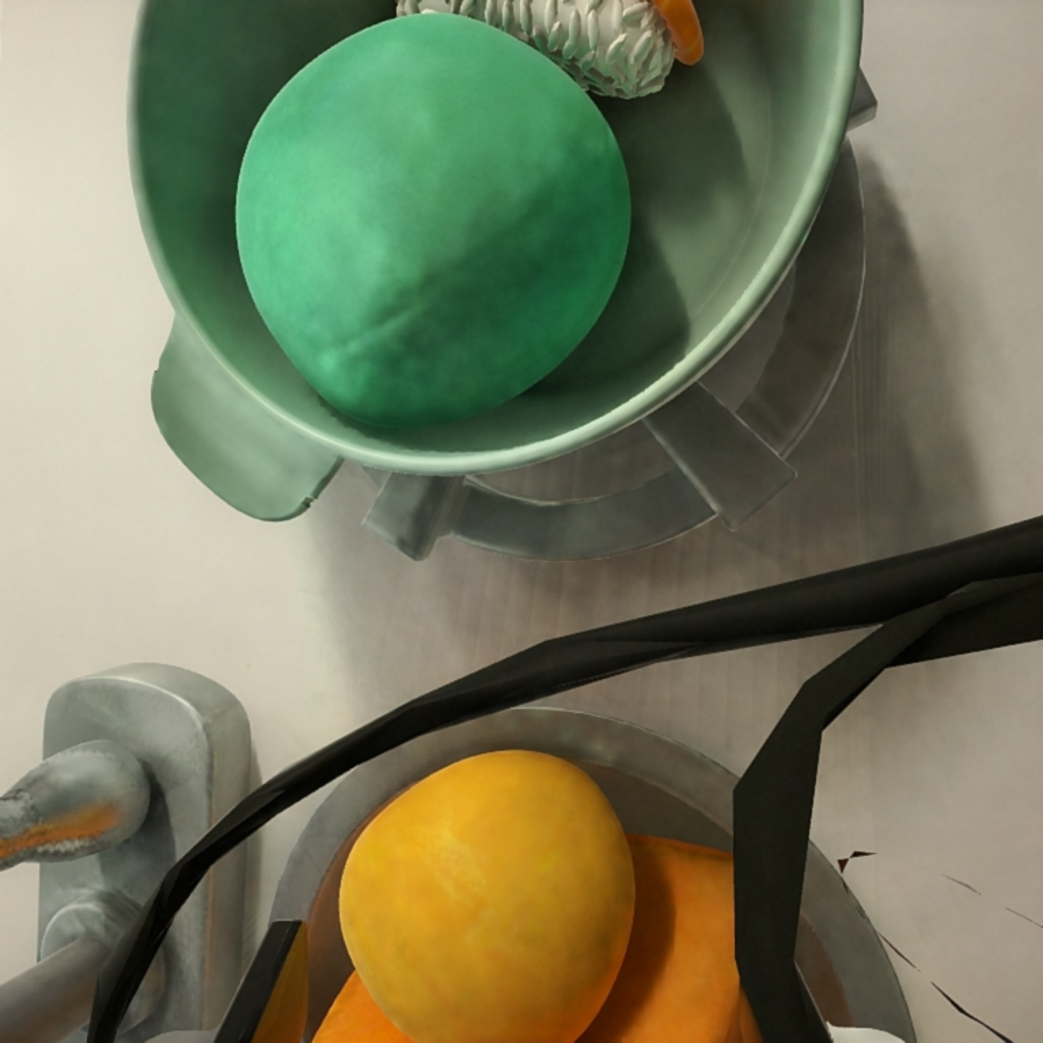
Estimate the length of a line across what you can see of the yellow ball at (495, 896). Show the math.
Physical span ≈ 6.3 cm
Edge pixels: (339, 896), (635, 896)
Apparent span = 635 - 339 = 296 px
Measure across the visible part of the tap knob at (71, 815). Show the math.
Physical span ≈ 2.6 cm
Edge pixels: (51, 756), (85, 856)
Apparent span = sqrt((85 - 51)^2 + (856 - 756)^2) = 106 px
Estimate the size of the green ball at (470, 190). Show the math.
Physical span ≈ 6.2 cm
Edge pixels: (267, 326), (596, 107)
Apparent span = sqrt((596 - 267)^2 + (326 - 107)^2) = 395 px
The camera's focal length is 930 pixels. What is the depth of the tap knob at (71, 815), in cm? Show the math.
Distance from the camera = focal length * physical span / apparent span = 930 * 2.6 / 106 = 22.8 cm
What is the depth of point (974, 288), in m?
0.19
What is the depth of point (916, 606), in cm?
8.3
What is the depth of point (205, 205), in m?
0.17
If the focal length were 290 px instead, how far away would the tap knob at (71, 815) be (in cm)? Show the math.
Distance from the camera = focal length * physical span / apparent span = 290 * 2.6 / 106 = 7.1 cm
